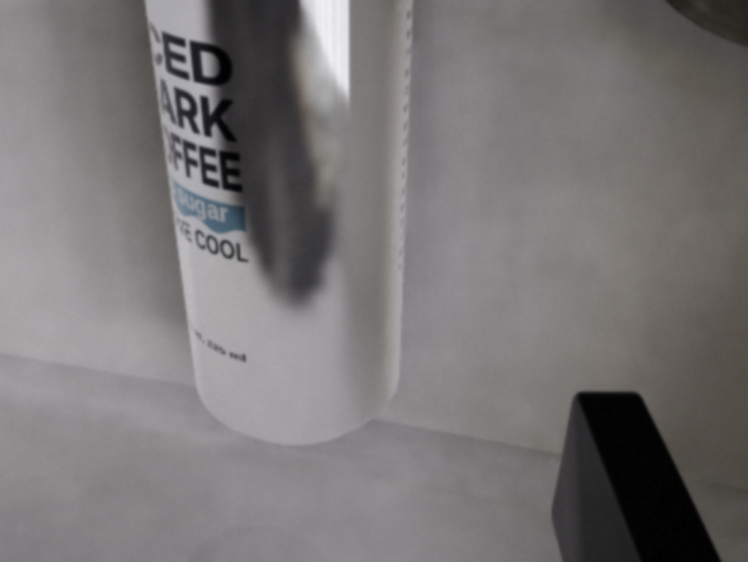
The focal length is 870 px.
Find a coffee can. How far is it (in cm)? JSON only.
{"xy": [250, 93], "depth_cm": 17.0}
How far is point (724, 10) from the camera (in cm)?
20.5
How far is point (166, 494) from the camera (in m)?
0.263
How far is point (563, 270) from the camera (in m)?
0.250
